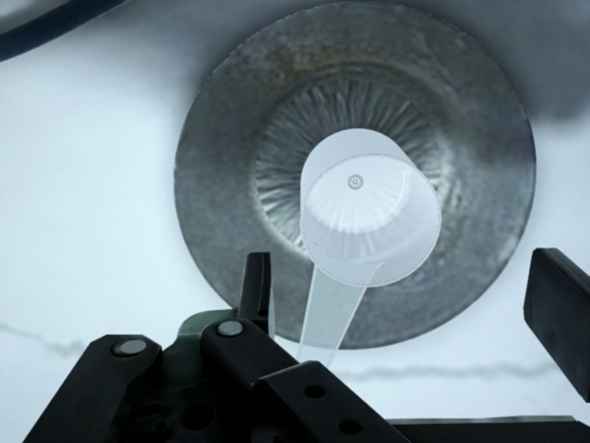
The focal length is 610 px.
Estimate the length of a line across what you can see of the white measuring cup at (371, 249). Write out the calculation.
Actual span ~ 4.3 cm
Edge pixels: (305, 248), (431, 251)
Span in the image = sqrt((431 - 305)**2 + (251 - 248)**2) = 126 px
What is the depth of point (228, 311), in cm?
13.1
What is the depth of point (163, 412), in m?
0.11
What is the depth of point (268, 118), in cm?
23.9
